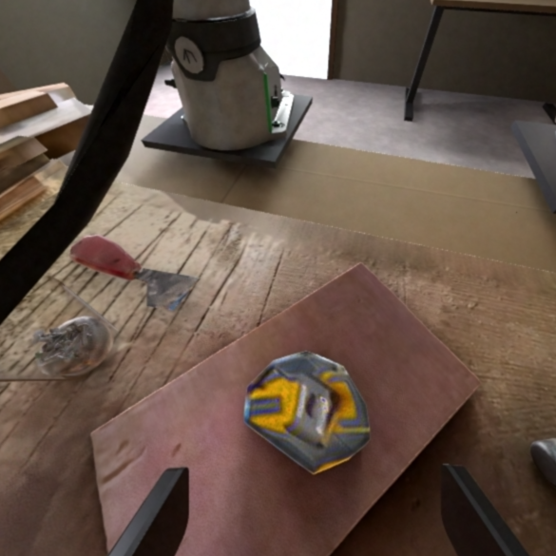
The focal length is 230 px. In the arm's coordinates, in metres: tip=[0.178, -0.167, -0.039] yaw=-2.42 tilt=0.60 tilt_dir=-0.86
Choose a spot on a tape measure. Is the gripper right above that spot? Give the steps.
Tape measure: at (294, 392)
Where the gripper would land: (311, 446)
Gap right in the image ≈ -0.011 m
Gap up in the image ≈ 0.027 m
Image right, in the arm's axes = (cos(yaw), sin(yaw)) = (cos(-2.42), sin(-2.42)) = (-0.751, -0.661)
Image up, in the arm's axes = (-sin(yaw), cos(yaw)) = (0.661, -0.751)
Move = gap right · image right + gap up · image up = -0.011 · (-0.751, -0.661) + 0.027 · (0.661, -0.751) = (0.026, -0.013) m
Target = tip + move = (0.178, -0.167) + (0.026, -0.013) = (0.204, -0.180) m
Distance to move = √(0.026² + (-0.013)²) = 0.029 m
Lined up (within 0.02 m)? 0.029 ≥ 0.02, so no
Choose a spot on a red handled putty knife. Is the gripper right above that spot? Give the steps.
Red handled putty knife: at (171, 290)
Where the gripper would land: (311, 446)
Gap right in the image ≈ -0.132 m
Gap up in the image ≈ 0.113 m
Image right, in the arm's axes = (cos(yaw), sin(yaw)) = (cos(-2.42), sin(-2.42)) = (-0.751, -0.661)
Image up, in the arm's axes = (-sin(yaw), cos(yaw)) = (0.661, -0.751)
Move = gap right · image right + gap up · image up = -0.132 · (-0.751, -0.661) + 0.113 · (0.661, -0.751) = (0.174, 0.002) m
Target = tip + move = (0.178, -0.167) + (0.174, 0.002) = (0.352, -0.165) m
Distance to move = √(0.174² + 0.002²) = 0.174 m
Lined up (within 0.02 m)? 0.174 ≥ 0.02, so no
